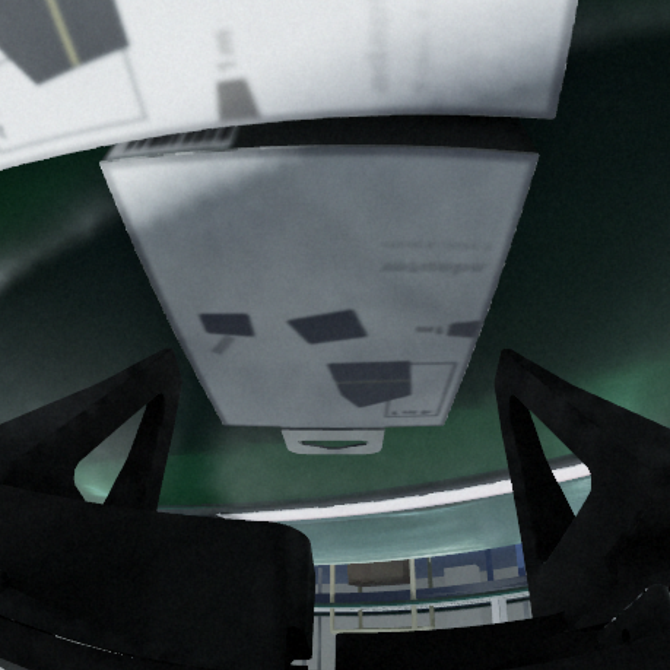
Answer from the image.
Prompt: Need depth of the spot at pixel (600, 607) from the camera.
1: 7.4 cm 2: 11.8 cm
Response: 1

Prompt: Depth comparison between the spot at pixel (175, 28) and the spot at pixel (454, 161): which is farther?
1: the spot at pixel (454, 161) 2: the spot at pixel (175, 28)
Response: 1

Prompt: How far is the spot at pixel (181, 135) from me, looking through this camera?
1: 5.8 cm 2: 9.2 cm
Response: 2

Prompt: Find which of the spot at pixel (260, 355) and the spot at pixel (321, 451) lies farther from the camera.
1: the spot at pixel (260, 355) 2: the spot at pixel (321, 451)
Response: 2

